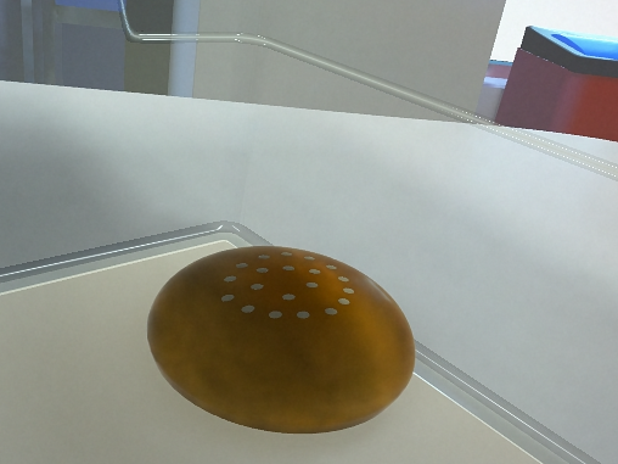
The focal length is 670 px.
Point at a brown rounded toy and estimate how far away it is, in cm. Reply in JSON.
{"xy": [293, 347], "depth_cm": 15.4}
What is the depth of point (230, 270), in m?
0.18
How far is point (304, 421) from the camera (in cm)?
15.1
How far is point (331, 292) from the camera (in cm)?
17.2
